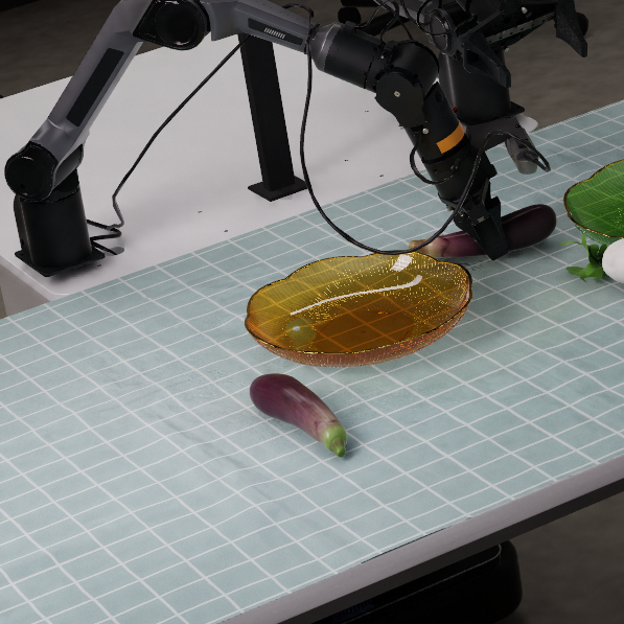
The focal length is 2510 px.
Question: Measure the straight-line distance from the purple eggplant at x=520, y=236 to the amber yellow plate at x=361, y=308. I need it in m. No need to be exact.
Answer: 0.2 m.

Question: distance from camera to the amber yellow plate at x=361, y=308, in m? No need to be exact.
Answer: 2.8 m.

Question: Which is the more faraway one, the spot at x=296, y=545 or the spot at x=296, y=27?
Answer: The spot at x=296, y=27.

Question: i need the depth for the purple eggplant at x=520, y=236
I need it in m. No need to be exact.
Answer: 2.8 m.

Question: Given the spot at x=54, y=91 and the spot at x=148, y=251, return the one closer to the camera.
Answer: The spot at x=148, y=251.

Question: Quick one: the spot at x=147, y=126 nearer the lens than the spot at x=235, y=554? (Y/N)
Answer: N.

